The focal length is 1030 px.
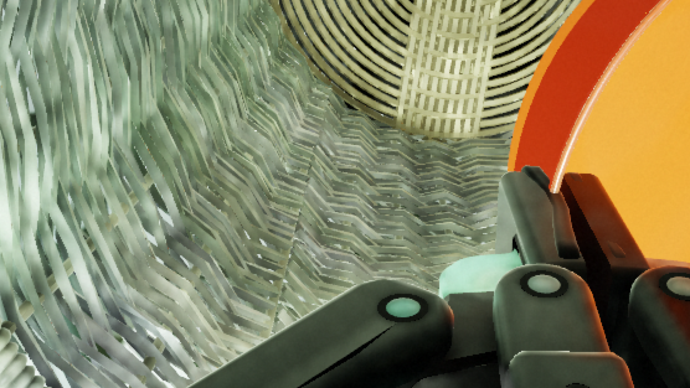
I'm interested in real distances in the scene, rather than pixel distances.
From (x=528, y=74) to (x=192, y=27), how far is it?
18.2 cm

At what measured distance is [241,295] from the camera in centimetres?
30.3

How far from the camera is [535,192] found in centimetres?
15.7

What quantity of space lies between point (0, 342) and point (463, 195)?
0.254m

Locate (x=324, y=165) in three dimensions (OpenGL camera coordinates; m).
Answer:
(-0.008, 0.011, -0.407)

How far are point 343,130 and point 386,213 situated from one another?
0.214 feet

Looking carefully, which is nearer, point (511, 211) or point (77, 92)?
point (511, 211)

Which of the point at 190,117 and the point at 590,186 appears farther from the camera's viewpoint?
the point at 190,117

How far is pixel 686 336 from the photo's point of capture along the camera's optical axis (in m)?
0.115

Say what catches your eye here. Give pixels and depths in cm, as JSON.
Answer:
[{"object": "wicker basket", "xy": [170, 56], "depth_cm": 32.9}]

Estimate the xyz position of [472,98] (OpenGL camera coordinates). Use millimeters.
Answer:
(58, 44, -472)

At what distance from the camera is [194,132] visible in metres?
0.328

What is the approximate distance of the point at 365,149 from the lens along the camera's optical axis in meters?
0.444

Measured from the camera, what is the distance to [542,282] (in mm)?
126

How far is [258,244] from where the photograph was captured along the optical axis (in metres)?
0.331

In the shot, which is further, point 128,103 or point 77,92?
point 128,103

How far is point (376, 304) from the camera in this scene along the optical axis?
4.82 inches

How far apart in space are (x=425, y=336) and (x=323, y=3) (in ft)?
1.193
